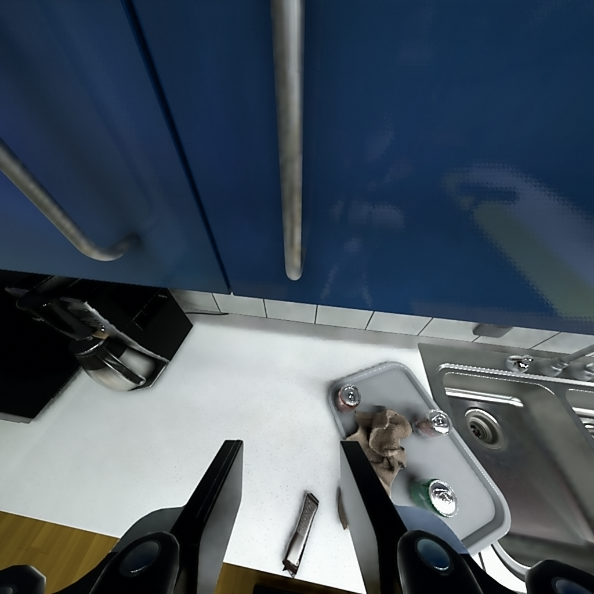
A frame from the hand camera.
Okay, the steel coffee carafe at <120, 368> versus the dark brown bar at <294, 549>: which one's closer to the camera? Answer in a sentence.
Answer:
Comparing the steel coffee carafe at <120, 368> and the dark brown bar at <294, 549>, the smaller distance from the camera belongs to the dark brown bar.
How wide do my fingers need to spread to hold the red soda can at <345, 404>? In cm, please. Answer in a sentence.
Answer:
The true width of the red soda can at <345, 404> is 6 centimeters.
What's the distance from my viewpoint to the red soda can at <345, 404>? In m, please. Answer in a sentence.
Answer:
The range from the camera to the red soda can at <345, 404> is 0.53 meters.
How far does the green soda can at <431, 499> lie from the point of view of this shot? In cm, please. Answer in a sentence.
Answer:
The camera is separated from the green soda can at <431, 499> by 41 centimeters.
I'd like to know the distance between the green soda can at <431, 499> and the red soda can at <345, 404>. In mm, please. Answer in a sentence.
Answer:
The red soda can at <345, 404> lies at a distance from the green soda can at <431, 499> of about 233 millimeters.
